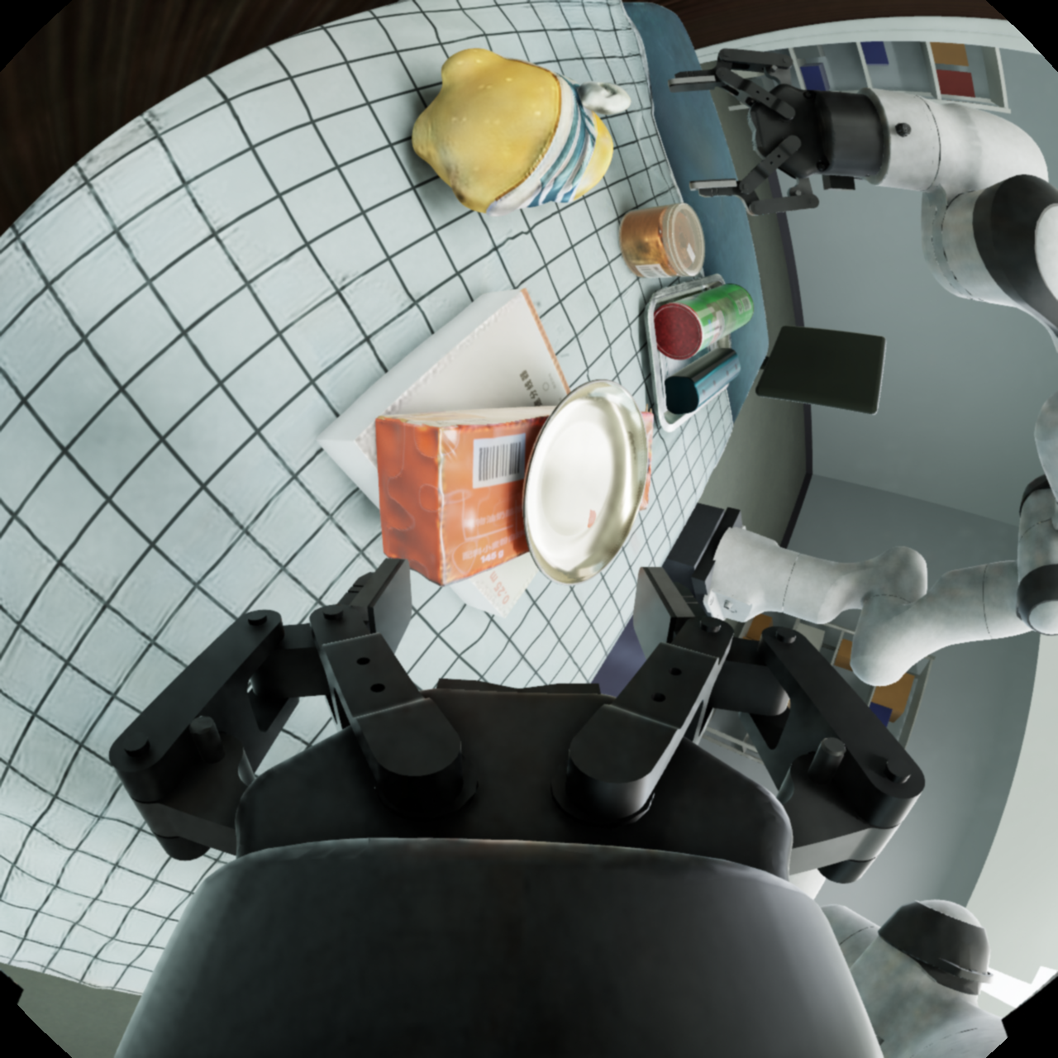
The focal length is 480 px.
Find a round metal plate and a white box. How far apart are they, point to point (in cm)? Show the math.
Round metal plate: pixel (561, 472), depth: about 30.5 cm
White box: pixel (461, 365), depth: about 29.4 cm
Offset across the image: about 9.4 cm
Depth offset = 30.5 - 29.4 = 1.1 cm
Total distance = sqrt(offset across the image^2 + depth offset^2) = sqrt(9.4^2 + 1.1^2) = 9.5 cm
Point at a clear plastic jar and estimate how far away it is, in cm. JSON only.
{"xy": [637, 231], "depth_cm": 42.5}
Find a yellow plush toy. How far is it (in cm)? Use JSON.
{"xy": [512, 155], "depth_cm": 22.9}
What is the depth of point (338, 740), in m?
0.069
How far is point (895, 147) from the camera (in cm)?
19.8
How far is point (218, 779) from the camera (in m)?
0.062
